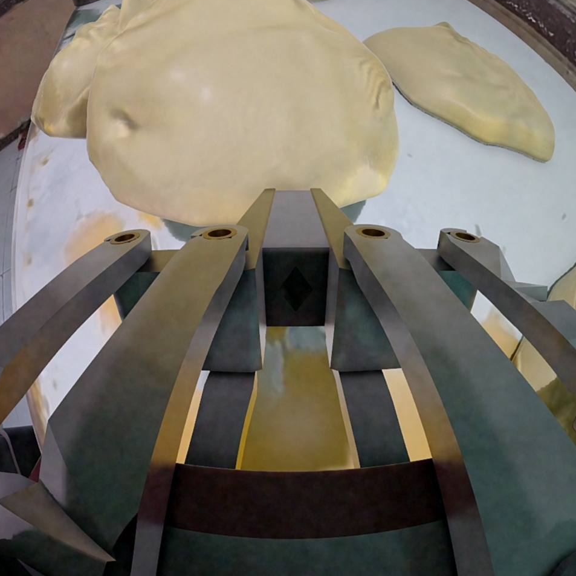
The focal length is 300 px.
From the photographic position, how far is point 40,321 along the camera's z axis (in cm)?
2.6

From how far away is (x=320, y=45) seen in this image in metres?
0.097

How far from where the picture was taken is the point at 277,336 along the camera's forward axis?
0.617 feet

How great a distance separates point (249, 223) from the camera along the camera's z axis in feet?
0.230

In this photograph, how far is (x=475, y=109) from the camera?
21.6cm

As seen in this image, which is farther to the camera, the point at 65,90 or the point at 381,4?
the point at 381,4

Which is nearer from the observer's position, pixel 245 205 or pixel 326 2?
pixel 245 205

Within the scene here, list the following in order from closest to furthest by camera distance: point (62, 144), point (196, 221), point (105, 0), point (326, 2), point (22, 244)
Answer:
point (196, 221)
point (22, 244)
point (62, 144)
point (326, 2)
point (105, 0)

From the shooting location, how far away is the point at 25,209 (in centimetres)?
22.1

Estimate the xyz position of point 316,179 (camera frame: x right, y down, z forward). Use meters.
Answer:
(0.012, -0.045, 0.118)

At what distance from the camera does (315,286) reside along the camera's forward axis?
63 mm

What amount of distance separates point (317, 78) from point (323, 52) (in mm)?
14

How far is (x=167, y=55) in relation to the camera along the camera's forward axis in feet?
0.275

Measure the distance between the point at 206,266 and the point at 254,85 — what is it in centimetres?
9.1

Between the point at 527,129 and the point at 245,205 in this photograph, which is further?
the point at 527,129

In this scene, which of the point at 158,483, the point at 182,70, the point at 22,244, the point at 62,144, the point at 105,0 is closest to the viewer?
the point at 158,483

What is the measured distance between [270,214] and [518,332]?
0.720 feet

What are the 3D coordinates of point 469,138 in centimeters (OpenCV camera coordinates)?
(18.2, -14.8, 23.7)

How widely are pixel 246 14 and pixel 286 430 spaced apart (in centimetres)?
22.0

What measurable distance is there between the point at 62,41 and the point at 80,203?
0.530 metres

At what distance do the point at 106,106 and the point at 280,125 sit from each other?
7.4cm

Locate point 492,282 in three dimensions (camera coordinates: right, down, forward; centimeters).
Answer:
(2.9, -0.1, 3.5)

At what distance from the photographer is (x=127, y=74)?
0.087 meters
